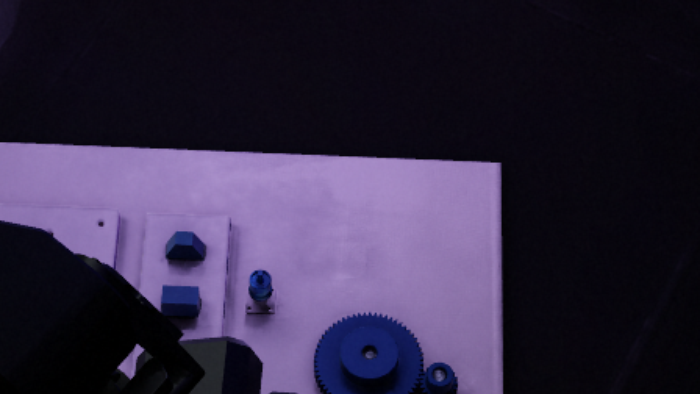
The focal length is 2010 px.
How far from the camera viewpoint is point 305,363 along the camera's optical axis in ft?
3.757

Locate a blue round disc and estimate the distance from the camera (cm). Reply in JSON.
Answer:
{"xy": [346, 360], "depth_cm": 112.3}

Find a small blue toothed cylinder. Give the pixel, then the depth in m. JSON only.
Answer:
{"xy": [425, 390], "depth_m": 1.127}

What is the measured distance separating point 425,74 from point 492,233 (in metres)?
0.124

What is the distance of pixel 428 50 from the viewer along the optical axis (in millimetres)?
1267

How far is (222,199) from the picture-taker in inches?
47.22

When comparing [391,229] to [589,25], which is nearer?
[391,229]

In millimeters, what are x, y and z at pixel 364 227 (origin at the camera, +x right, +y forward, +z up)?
(9, 1192, -18)

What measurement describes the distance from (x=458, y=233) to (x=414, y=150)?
67 millimetres

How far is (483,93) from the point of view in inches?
49.29

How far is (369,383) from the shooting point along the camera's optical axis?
3.685 feet

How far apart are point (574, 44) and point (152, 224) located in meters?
0.297

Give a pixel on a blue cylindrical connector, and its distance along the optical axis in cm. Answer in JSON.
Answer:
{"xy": [261, 291], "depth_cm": 114.2}

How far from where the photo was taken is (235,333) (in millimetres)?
1154

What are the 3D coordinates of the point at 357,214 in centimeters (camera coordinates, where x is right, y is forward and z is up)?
(0.4, 119.6, -1.1)

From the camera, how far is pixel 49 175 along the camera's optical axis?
47.42 inches

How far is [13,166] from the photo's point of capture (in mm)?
1207

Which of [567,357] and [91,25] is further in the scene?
[91,25]

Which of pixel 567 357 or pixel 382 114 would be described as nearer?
pixel 567 357

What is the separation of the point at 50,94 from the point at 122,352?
0.438m
